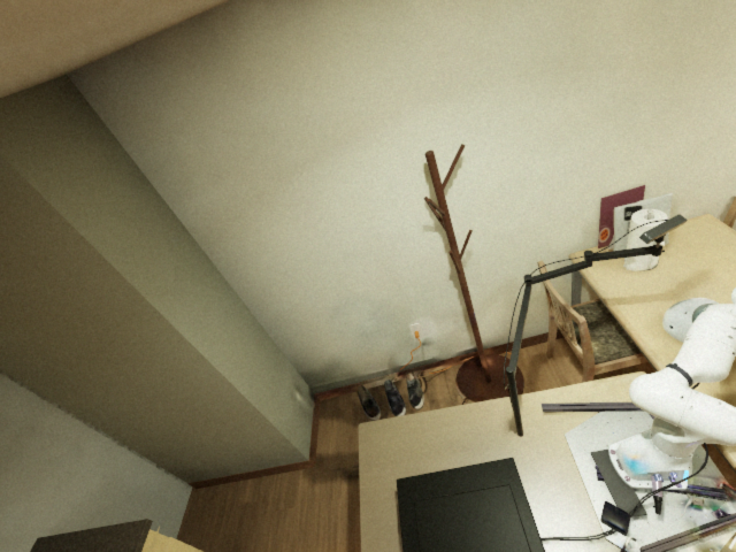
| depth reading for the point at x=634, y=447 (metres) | 1.19 |
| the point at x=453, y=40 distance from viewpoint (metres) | 1.43 |
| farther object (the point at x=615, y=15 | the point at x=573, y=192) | point at x=573, y=192 |
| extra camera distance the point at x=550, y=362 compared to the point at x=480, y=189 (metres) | 0.67 |
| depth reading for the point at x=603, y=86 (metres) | 1.58 |
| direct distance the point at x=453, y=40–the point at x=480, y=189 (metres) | 0.67 |
